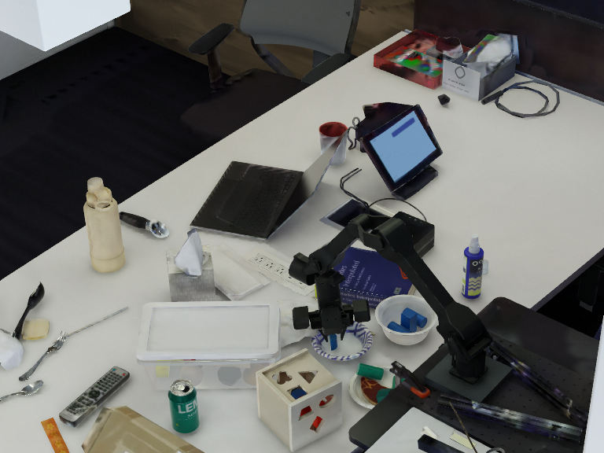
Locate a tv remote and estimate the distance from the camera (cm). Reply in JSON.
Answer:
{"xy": [83, 405], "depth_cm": 294.7}

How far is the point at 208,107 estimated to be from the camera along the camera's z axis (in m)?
4.607

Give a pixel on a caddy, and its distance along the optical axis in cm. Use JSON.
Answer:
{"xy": [451, 79], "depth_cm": 409.8}

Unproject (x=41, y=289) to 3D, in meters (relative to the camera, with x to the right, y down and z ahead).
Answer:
(-0.675, 0.164, 3.268)

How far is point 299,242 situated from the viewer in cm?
347.9

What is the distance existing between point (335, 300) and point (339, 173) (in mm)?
815

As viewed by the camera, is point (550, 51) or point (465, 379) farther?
point (550, 51)

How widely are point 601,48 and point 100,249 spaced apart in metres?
1.704

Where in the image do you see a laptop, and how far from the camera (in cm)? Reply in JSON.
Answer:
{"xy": [239, 206], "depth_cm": 360.2}

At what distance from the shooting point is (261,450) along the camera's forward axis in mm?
2851

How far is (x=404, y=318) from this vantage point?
312.3 cm

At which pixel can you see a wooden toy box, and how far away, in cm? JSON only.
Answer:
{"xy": [280, 397], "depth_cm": 278.8}

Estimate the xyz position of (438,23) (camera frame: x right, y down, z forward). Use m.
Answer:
(0.471, -0.699, 4.356)

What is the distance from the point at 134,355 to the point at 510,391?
943 mm

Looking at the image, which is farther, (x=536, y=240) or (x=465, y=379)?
(x=536, y=240)

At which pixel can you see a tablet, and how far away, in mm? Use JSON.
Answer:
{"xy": [399, 152], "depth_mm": 3622}

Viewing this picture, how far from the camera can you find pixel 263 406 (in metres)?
2.890

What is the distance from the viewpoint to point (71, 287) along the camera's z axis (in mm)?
3342

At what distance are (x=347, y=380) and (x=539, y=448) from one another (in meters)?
0.570

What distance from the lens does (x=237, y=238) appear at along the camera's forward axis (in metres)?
3.500

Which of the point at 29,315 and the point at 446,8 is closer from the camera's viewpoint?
the point at 29,315

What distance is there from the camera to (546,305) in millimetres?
3694

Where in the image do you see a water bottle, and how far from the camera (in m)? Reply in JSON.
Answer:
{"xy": [96, 210], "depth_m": 3.279}
